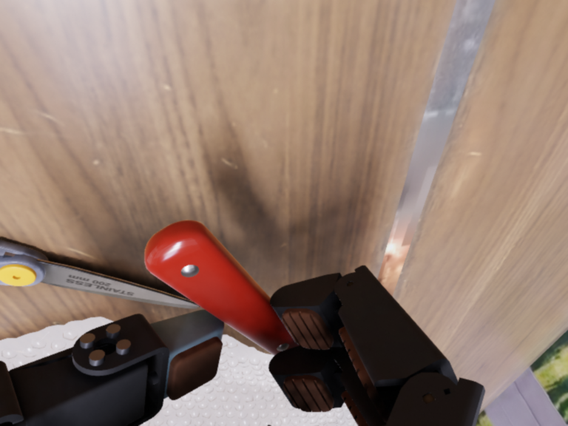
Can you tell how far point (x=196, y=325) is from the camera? 0.124 meters
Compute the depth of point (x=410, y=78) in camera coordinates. 0.158 meters
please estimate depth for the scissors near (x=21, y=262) 0.163 meters
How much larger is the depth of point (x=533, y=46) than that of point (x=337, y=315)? 0.042 meters
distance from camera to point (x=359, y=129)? 0.170 meters
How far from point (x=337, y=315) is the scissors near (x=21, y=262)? 0.144 meters
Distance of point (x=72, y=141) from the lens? 0.142 meters
